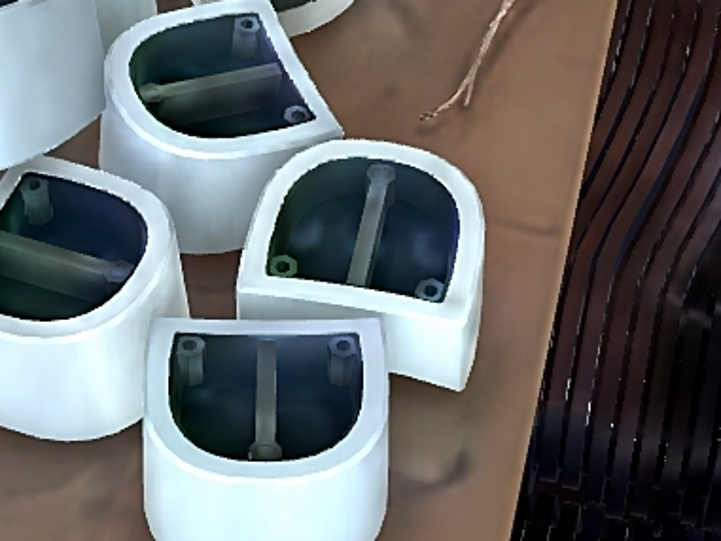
In terms of depth, which comes first from the camera: pixel [695, 239] or pixel [182, 521]?
Pixel [182, 521].
Pixel [154, 229] and pixel [642, 263]: which of them is farther from the lens?
Pixel [642, 263].
Is the separation between pixel [390, 275] and the camera under 0.63 meters?
Yes.
Along the viewing direction, how far away is pixel [343, 328], in metres? A rough figure will do.
0.45 meters.
What's the distance to pixel [474, 275] from the camera position, in metres? A rough figure will do.
0.45 meters.
